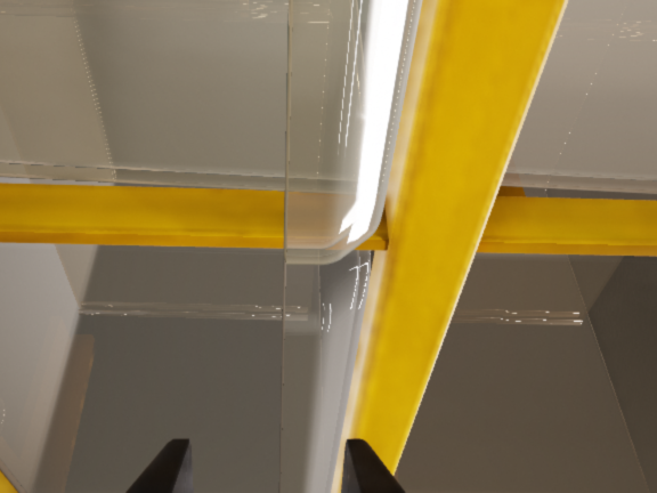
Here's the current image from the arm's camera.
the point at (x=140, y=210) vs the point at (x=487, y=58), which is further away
point at (x=140, y=210)
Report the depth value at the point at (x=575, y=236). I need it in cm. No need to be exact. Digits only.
9
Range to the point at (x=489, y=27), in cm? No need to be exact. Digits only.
6
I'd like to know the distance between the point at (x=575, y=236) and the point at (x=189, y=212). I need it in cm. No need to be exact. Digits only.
5
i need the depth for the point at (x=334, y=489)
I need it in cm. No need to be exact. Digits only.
16
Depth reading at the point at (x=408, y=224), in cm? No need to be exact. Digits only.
8
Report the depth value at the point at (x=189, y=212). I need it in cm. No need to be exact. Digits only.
9
